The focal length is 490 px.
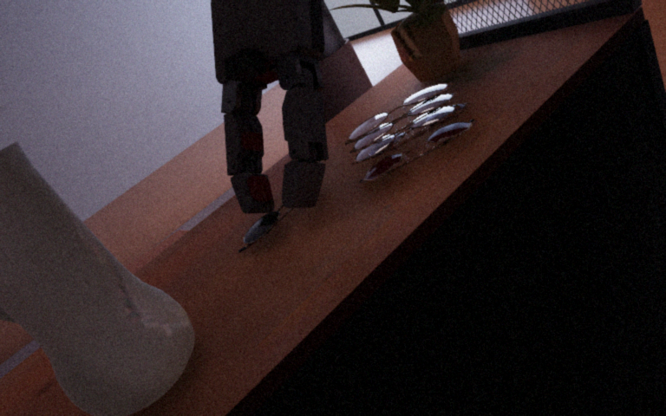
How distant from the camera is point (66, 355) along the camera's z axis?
1.156 feet

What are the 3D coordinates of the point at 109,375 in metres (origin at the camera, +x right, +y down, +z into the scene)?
(-0.160, 0.120, 0.353)

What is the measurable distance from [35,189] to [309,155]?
0.243m

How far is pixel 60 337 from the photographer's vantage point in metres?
0.347

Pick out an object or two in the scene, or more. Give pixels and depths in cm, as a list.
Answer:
- potted green succulent (437, 40): 66.6 cm
- wire glasses (376, 151): 51.3 cm
- round dark sunglasses (269, 223): 52.5 cm
- red sunglasses (447, 130): 49.5 cm
- white jug vase (147, 347): 36.5 cm

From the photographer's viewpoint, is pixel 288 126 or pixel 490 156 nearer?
pixel 490 156

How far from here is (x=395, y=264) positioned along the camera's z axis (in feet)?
1.307

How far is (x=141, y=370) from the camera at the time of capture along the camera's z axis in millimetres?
361

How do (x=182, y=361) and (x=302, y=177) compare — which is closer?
(x=182, y=361)

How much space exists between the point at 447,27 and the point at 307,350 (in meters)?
0.491

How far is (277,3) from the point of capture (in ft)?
1.675

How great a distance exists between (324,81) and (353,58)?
88mm

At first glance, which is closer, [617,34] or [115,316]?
[115,316]

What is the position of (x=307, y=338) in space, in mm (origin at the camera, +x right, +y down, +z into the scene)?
(-19, 96, 362)

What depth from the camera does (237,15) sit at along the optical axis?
557 millimetres

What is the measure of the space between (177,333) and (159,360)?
0.084ft

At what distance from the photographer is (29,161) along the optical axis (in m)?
0.348

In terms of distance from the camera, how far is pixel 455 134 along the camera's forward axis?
47.7cm
